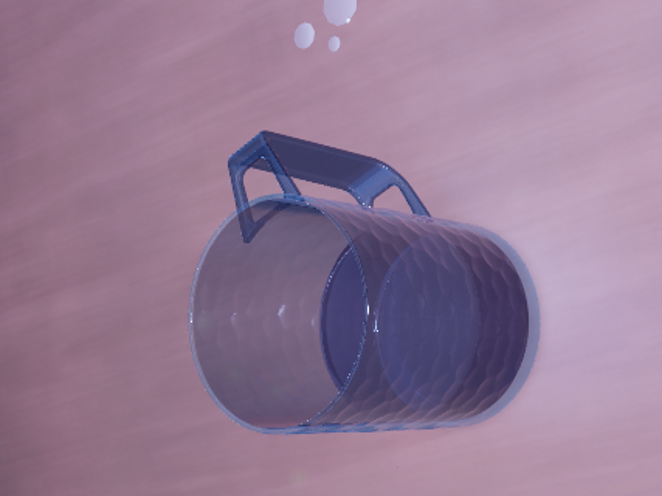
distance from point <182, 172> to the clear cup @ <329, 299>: 0.126 meters
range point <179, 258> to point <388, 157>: 0.112 meters
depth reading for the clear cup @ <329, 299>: 0.672 meters
